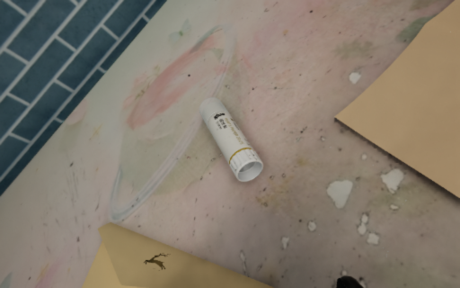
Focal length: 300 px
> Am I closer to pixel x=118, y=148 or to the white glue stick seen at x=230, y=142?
white glue stick seen at x=230, y=142
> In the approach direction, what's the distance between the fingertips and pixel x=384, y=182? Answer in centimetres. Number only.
10
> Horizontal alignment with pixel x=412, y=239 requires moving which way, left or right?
right
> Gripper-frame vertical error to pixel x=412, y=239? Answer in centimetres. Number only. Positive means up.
-5
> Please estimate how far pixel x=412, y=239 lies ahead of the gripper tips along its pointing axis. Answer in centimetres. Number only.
7
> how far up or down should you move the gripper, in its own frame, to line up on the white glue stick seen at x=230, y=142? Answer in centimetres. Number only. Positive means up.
-3
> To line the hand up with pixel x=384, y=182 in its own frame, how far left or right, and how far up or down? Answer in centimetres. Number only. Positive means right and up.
[10, -3]
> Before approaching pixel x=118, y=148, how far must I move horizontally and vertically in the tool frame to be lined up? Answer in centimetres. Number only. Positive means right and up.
[-15, -10]
